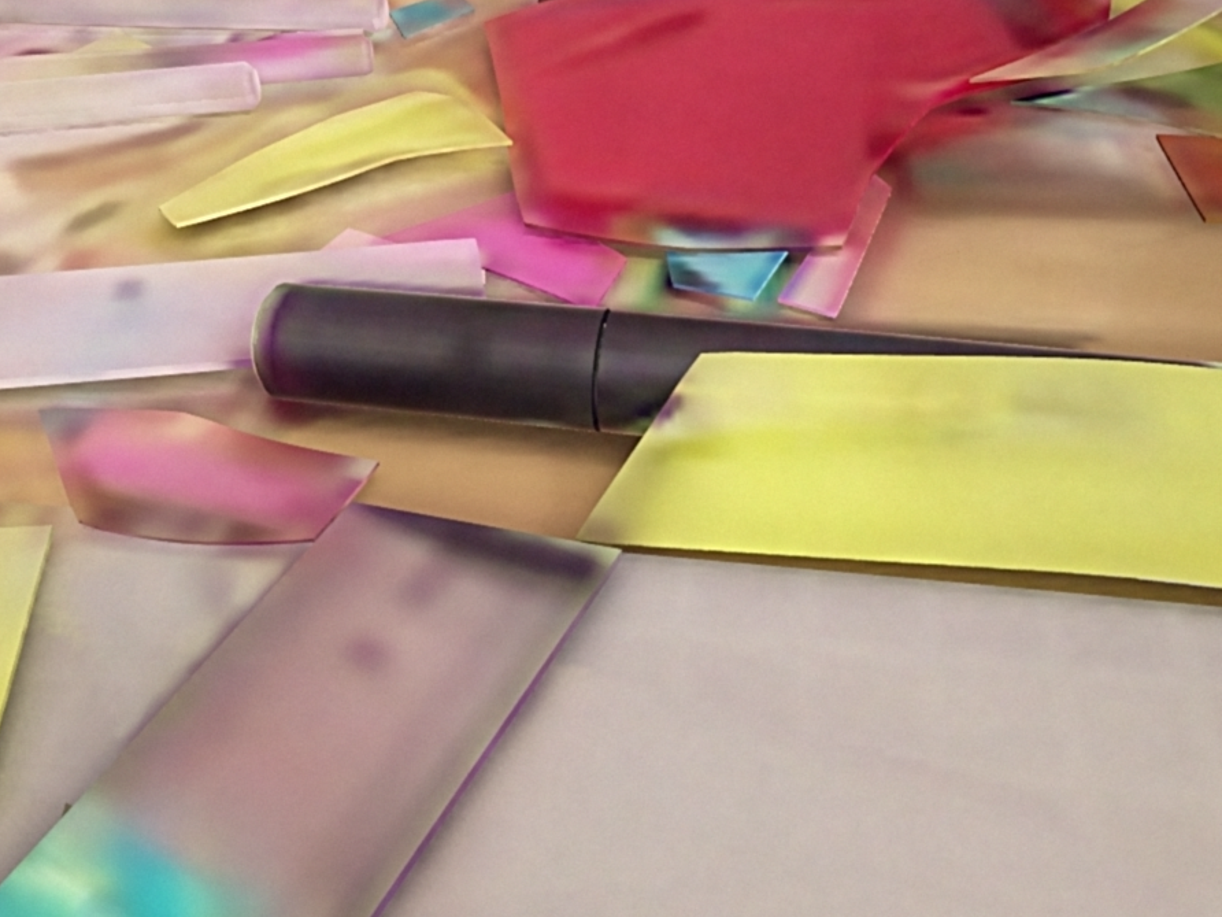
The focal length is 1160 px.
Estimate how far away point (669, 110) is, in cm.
15.9
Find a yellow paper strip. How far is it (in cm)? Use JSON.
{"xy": [1039, 479], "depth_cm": 9.8}
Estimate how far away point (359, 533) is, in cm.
10.5
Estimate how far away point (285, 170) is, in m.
0.156
